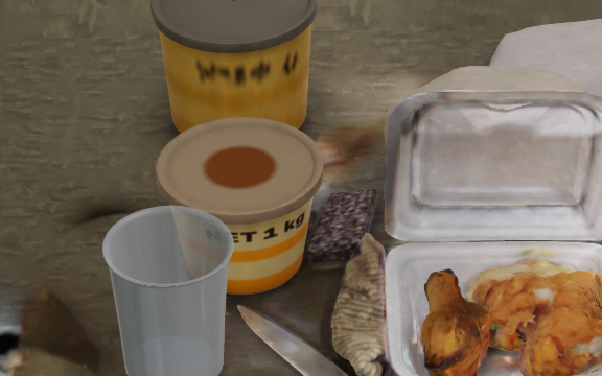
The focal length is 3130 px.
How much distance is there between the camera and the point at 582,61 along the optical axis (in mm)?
2889

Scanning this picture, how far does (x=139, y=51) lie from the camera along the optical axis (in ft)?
9.807

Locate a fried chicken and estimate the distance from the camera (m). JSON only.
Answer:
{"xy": [552, 352], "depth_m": 2.519}

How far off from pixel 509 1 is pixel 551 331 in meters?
0.595

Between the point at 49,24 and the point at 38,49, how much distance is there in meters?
0.044

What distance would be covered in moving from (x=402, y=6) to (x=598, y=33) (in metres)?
0.217

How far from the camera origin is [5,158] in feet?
9.361

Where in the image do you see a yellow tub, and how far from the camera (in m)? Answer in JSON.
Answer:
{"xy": [209, 44], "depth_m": 2.764}

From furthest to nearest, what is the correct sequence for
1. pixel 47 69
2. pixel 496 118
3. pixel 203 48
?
pixel 47 69, pixel 203 48, pixel 496 118

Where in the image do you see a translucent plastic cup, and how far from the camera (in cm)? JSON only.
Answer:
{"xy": [167, 263], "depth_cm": 259.4}

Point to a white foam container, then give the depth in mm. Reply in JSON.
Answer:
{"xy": [546, 144], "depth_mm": 2596}

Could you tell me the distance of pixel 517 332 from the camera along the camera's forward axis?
8.466 feet

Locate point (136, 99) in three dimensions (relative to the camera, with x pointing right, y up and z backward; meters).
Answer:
(-0.154, 0.083, -2.924)

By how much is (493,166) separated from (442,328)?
0.164 metres

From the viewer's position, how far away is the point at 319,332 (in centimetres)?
263.7

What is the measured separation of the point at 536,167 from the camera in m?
2.620

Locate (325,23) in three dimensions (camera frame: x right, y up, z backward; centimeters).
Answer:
(2.4, 15.9, -302.1)

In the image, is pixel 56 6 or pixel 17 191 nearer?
pixel 17 191

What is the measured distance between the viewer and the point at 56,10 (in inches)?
120.10

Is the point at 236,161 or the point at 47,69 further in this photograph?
the point at 47,69

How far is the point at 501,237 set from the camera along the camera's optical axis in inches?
104.63
